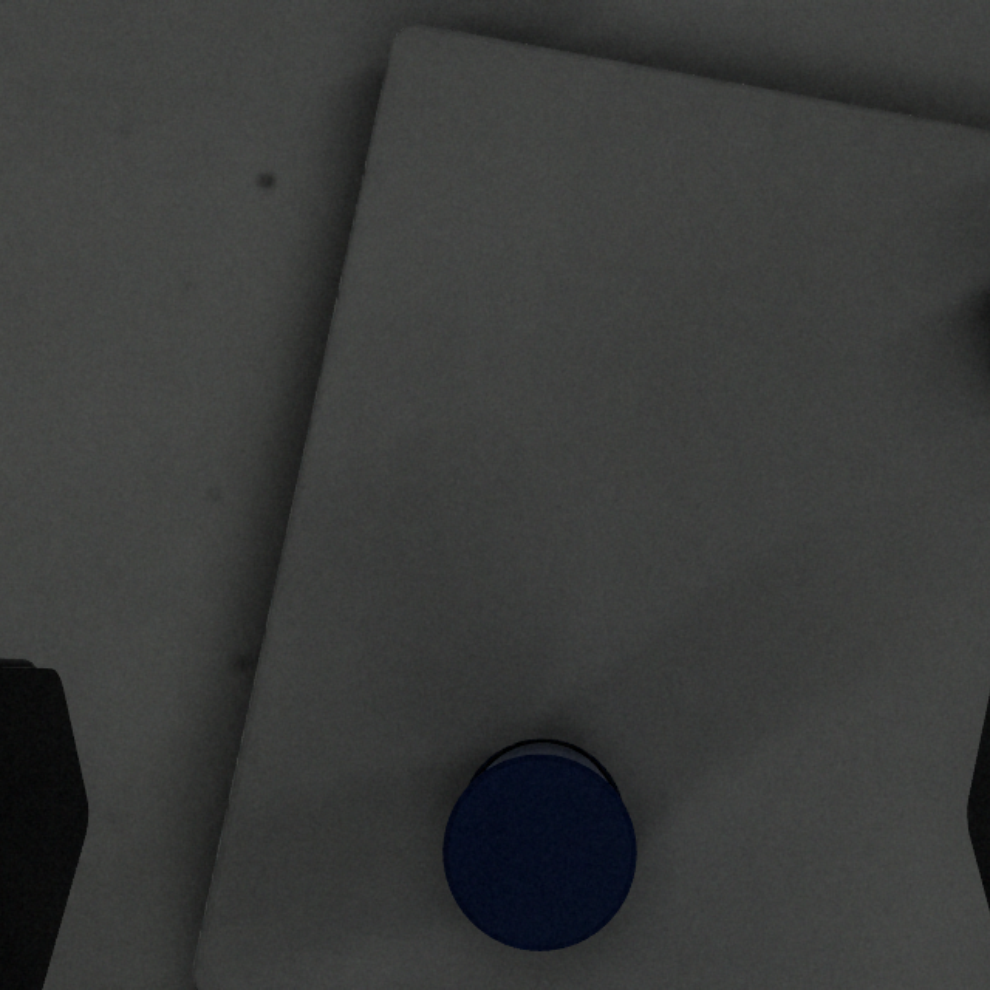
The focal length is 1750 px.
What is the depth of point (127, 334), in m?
0.201
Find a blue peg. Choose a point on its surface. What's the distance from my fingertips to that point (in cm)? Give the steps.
Where the fingertips would meet: pixel (527, 736), depth ~ 9.7 cm
Blue peg: pixel (543, 871), depth ~ 14.4 cm
Forward = object depth - fingertip depth = 14.4 - 9.7 = 4.7 cm
Right of the fingertips ~ 0.1 cm
Down from the fingertips ~ 1.8 cm
Total distance = sqrt(forward**2 + right**2 + down**2) = sqrt(4.7**2 + 0.1**2 + 1.8**2) = 5.0 cm
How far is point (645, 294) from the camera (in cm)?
18.7
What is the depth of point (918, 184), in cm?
18.9
